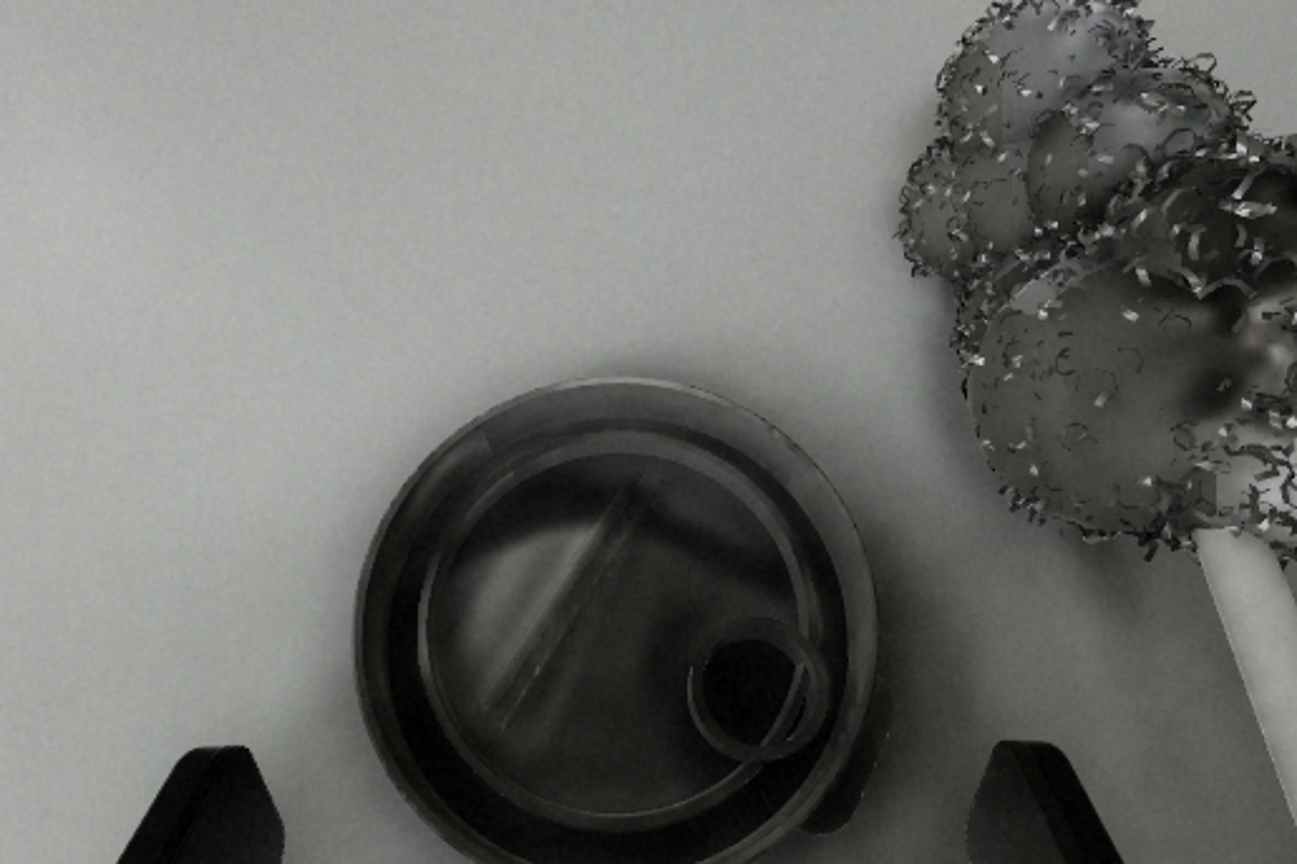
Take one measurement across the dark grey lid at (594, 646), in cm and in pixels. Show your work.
Physical size ~ 8.2 cm
Edge pixels: (370, 737), (863, 539)
Apparent size = sqrt((863 - 370)**2 + (737 - 539)**2) = 531 px
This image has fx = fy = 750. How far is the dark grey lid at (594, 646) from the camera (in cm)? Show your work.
Distance from the camera = focal length * physical size / apparent size = 750 * 8.2 / 531 = 11.6 cm
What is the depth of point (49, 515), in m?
0.140
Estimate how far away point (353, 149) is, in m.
0.183
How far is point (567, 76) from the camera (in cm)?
19.6
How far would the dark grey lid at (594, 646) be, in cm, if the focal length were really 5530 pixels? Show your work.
Distance from the camera = focal length * physical size / apparent size = 5530 * 8.2 / 531 = 85.4 cm
